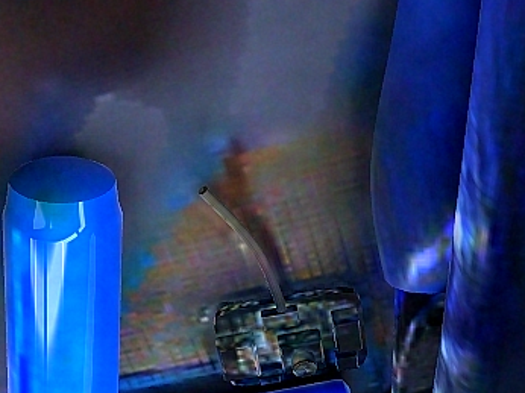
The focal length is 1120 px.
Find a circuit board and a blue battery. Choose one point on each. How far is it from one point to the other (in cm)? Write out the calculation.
Circuit board: at (278, 352), depth ≈ 15.5 cm
Blue battery: at (73, 314), depth ≈ 12.8 cm
Difference in the image plane ≈ 2.9 cm
Depth difference = 15.5 - 12.8 = 2.7 cm
Distance = sqrt(difference in the image plane^2 + depth difference^2) = sqrt(2.9^2 + 2.7^2) = 4.0 cm
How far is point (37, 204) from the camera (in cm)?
12.4
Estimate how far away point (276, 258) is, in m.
0.146
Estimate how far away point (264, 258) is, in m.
0.143
